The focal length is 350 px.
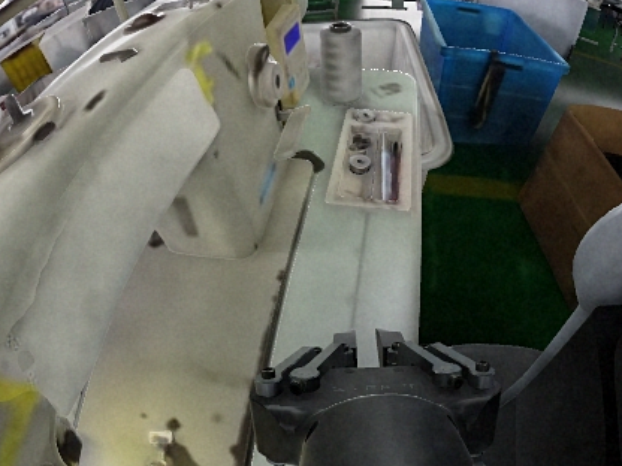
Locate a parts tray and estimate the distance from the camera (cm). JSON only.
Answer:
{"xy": [362, 193], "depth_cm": 39.3}

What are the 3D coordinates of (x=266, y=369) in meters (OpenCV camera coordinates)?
(-0.017, 0.048, 0.118)

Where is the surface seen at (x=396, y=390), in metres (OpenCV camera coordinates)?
(0.030, 0.055, 0.113)

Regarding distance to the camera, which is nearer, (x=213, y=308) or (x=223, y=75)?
(x=223, y=75)

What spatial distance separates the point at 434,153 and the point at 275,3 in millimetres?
432

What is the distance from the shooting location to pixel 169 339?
0.298 meters

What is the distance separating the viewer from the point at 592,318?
0.175 meters

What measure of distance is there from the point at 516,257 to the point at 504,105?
27.40 inches

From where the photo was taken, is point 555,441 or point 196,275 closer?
point 555,441

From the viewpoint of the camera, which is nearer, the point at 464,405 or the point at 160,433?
the point at 464,405

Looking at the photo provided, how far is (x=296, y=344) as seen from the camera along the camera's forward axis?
0.933ft

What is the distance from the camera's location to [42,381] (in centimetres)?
10.8

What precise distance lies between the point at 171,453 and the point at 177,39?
0.298 metres

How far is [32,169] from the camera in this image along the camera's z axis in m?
0.112

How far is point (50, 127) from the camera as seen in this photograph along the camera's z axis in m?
0.123

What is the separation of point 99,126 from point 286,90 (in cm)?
25.6

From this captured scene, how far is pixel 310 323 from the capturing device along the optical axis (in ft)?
0.967

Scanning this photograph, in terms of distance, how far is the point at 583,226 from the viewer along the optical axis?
86.9 centimetres

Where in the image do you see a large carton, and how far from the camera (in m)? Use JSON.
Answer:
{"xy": [589, 181], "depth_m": 0.816}
